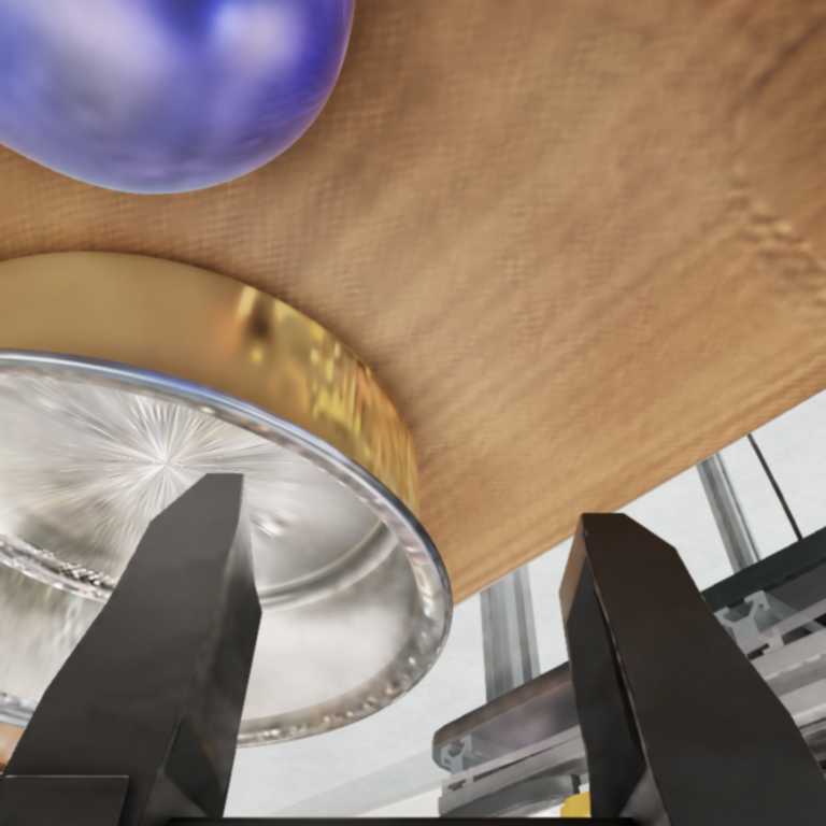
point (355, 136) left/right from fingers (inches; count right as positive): -0.3
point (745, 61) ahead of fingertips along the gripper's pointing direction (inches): 1.0
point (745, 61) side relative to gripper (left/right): right
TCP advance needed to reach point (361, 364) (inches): 0.8
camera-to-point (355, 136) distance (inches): 3.5
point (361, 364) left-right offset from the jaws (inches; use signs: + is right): -0.3
